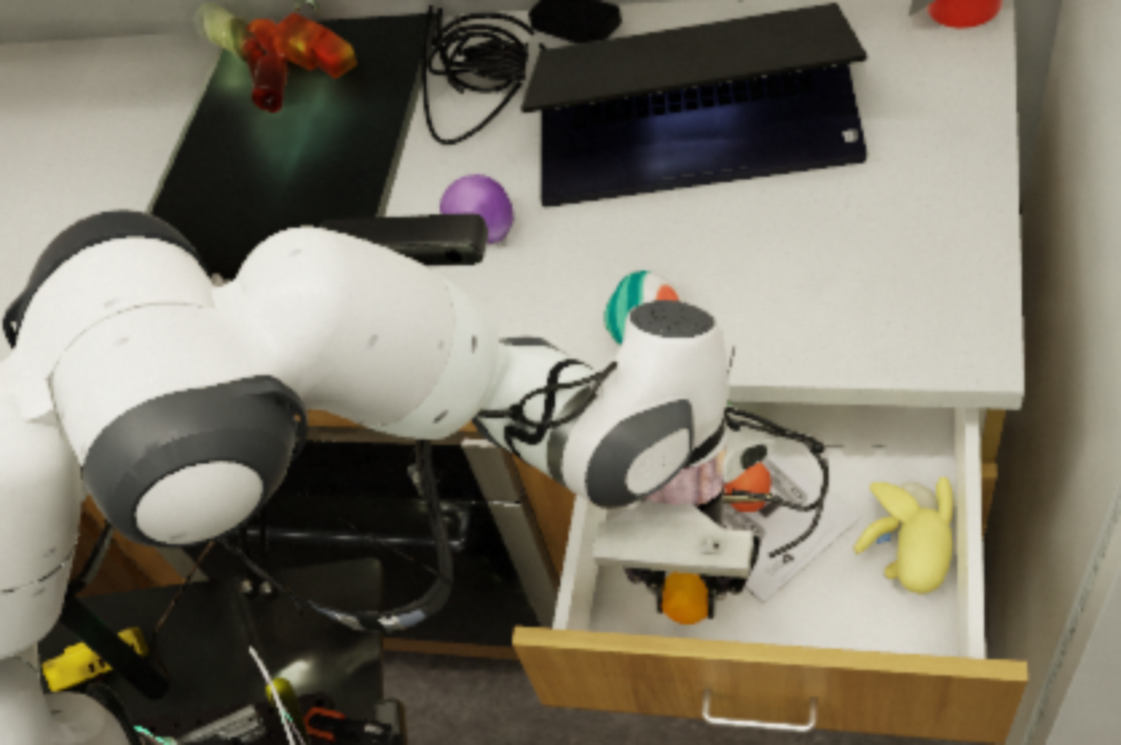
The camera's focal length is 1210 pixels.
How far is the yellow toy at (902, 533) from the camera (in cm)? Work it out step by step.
Real span ≈ 10.3 cm
Opposite edges: (902, 485), (902, 583)
Apparent span = 583 - 485 = 98 px
Distance = focal length * real span / apparent span = 1210 * 10.3 / 98 = 127.2 cm
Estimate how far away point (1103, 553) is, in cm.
114.8
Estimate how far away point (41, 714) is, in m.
0.852
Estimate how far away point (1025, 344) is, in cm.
164.9
